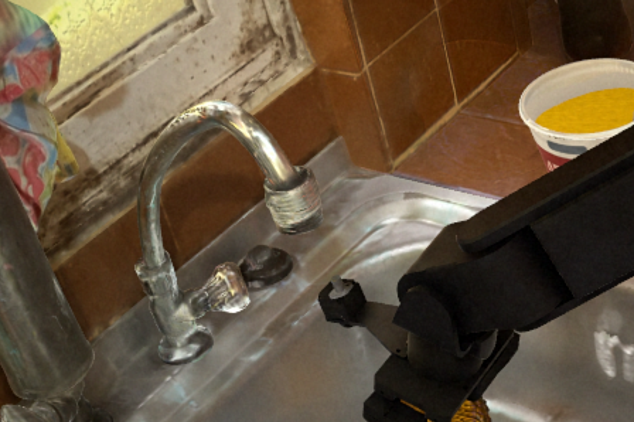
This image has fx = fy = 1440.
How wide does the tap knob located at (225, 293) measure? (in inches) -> 1.1 inches.
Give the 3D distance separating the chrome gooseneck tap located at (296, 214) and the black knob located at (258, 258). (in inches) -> 10.0 inches.
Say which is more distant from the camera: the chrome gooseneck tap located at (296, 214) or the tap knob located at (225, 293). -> The tap knob.
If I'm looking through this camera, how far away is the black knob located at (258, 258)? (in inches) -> 44.7 inches.
